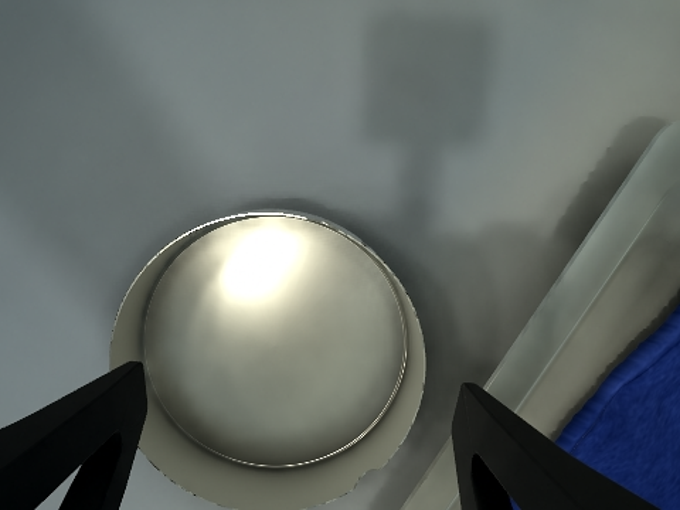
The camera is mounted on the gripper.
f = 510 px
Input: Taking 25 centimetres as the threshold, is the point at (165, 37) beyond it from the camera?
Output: no
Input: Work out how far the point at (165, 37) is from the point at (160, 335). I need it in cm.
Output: 11.7 centimetres
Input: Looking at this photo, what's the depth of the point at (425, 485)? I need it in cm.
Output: 18.6 centimetres
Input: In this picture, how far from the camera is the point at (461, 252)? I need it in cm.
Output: 21.2 centimetres
